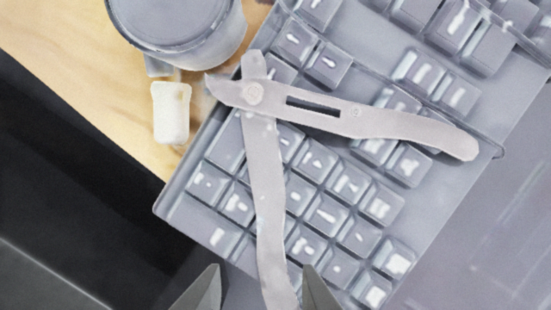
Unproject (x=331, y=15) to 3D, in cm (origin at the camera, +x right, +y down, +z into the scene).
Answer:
(2.6, -6.3, 14.6)

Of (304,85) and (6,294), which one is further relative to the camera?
(6,294)

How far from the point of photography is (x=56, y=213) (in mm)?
232

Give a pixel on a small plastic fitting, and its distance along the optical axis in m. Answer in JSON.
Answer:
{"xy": [176, 131], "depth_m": 0.162}

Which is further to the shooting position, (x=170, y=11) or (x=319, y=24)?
(x=319, y=24)

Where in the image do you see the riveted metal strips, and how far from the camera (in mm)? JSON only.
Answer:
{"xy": [272, 203], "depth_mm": 152}

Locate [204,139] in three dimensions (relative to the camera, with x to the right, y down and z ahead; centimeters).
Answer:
(-3.5, -0.8, 15.9)

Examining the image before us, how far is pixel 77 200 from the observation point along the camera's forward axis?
0.26m

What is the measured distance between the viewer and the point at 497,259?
0.42m

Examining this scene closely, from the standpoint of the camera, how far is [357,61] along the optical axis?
0.15m

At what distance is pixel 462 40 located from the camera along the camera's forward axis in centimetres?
14.4

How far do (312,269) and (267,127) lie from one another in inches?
2.65

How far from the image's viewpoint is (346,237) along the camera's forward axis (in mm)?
155

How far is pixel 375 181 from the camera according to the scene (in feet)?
0.51

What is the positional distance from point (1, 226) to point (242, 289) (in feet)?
1.00

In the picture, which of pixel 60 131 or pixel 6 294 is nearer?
pixel 6 294

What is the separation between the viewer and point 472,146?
147 mm

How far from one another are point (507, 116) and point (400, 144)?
0.165ft
